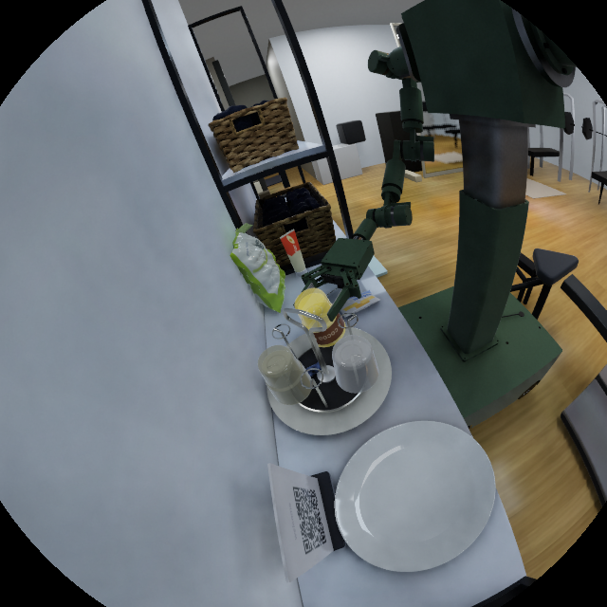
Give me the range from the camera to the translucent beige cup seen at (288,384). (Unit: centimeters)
42.7
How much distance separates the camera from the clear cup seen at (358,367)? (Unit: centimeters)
37.4
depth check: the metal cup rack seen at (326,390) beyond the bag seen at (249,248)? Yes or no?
No.
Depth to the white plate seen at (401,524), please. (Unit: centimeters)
26.9
